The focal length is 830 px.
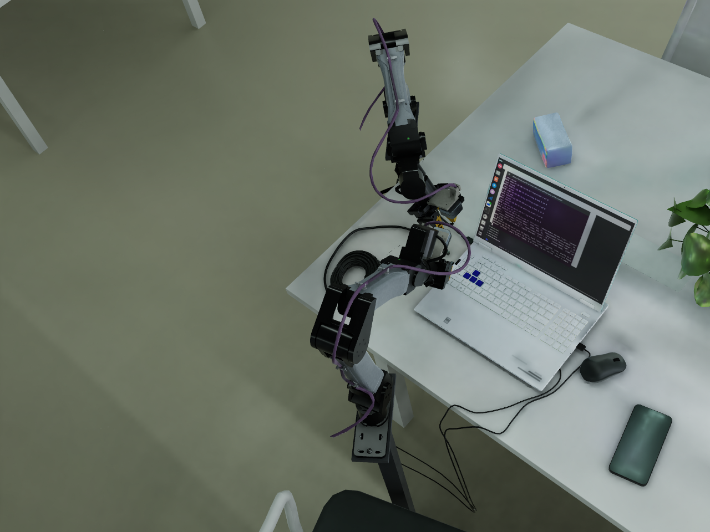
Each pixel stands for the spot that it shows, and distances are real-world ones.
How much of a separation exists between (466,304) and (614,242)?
364 millimetres

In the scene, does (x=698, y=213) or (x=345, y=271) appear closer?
(x=698, y=213)

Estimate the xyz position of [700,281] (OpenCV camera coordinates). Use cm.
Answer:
(72.9, 3.3, 176.2)

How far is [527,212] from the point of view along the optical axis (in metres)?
1.918

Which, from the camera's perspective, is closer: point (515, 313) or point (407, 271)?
point (407, 271)

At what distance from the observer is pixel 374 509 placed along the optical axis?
209.6cm

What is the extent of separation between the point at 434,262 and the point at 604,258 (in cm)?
37.1

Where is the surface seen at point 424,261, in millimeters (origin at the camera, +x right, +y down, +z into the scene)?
(148, -9, 1790)

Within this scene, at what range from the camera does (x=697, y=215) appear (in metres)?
1.762

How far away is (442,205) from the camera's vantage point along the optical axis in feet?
6.287

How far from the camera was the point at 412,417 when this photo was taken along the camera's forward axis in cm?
264.7

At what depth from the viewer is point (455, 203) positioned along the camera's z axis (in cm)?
191.9

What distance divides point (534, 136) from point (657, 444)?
898 mm

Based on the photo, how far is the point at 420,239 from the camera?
173.3 centimetres

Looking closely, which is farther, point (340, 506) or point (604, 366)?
point (340, 506)

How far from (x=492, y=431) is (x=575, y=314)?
338mm

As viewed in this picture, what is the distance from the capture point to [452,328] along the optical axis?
192.7cm
